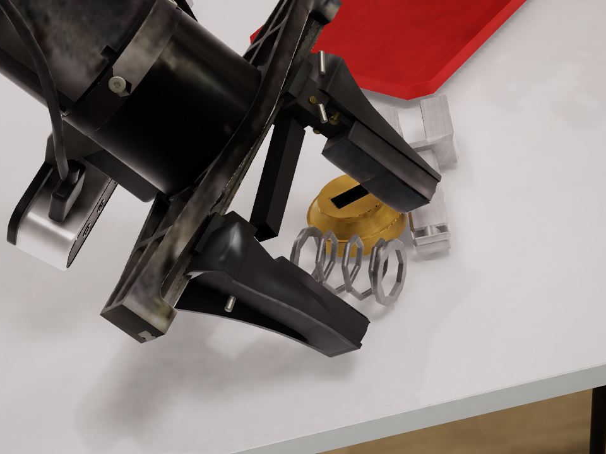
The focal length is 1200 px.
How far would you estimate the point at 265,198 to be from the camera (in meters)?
0.447

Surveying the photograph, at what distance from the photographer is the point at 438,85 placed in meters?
0.578

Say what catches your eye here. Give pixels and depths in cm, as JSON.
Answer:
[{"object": "spring", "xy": [374, 268], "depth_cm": 46.4}]

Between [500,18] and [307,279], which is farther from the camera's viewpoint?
[500,18]

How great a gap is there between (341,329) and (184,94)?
10.3cm

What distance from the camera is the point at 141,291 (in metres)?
0.400

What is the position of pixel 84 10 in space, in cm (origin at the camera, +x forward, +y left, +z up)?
(39.6, 7.3, 7.2)

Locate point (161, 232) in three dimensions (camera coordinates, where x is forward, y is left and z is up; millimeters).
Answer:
(413, 49, -2)

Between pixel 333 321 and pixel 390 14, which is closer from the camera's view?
pixel 333 321

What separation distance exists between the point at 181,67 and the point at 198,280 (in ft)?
0.265

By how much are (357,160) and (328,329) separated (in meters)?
0.073

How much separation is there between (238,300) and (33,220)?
8.8 centimetres

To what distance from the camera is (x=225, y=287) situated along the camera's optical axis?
43.9 cm

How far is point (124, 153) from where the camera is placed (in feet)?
1.388

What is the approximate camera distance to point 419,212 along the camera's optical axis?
50.4 cm

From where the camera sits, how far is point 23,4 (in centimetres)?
39.1

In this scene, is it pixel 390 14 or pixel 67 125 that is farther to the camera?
pixel 390 14

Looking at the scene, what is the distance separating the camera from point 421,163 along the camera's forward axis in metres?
0.479
